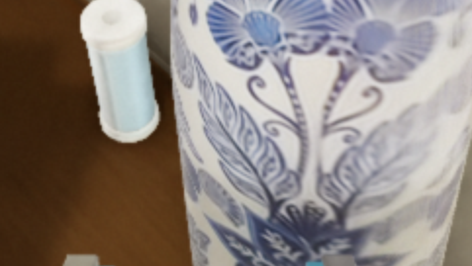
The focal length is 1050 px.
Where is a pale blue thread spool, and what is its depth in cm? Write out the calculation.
Location: (116, 61)
Endpoints: (94, 74), (148, 63)
Size in pixels = sqrt((148 - 94)^2 + (74 - 63)^2) = 55 px
True size ≈ 2.0 cm
Distance = focal length * true size / size in pixels = 1050 * 2.0 / 55 = 38.2 cm
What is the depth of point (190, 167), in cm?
25.6
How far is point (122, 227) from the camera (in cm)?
37.9
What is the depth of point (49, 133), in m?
0.409
